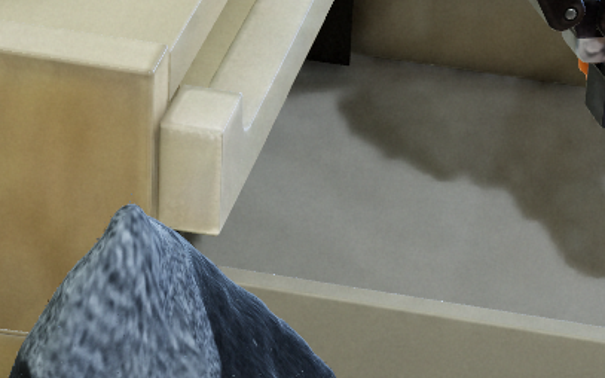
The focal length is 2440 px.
Of the two, the point at (31, 23) and the point at (402, 69), the farther is the point at (402, 69).
In camera coordinates, the point at (568, 149) has a depth of 1.036 m.
In this image, the depth of the point at (568, 344) is roughly 0.762 m.
Of the point at (103, 283) and the point at (223, 64), the camera is farther from the point at (223, 64).
Judging by eye, the point at (100, 67) is 0.716 m from the camera.
